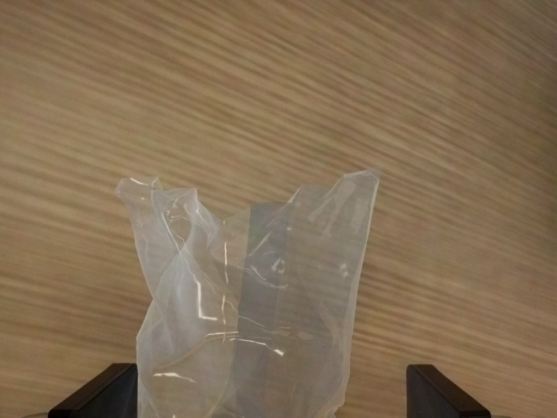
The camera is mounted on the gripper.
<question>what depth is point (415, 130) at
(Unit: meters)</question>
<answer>0.189 m</answer>
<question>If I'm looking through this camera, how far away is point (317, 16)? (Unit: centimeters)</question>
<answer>16.9 cm</answer>
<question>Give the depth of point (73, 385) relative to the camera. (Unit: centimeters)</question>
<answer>16.1 cm</answer>
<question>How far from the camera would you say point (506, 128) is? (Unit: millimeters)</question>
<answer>204 mm</answer>
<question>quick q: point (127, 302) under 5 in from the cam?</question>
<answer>No</answer>
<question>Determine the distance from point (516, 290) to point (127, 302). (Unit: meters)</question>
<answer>0.201 m</answer>
